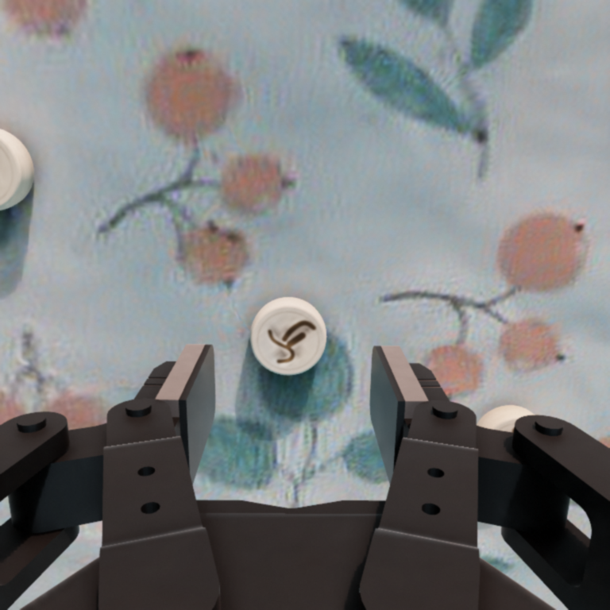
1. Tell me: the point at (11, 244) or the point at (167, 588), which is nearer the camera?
point at (167, 588)
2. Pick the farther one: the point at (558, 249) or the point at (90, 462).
point at (558, 249)
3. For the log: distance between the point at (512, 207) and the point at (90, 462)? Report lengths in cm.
14.5
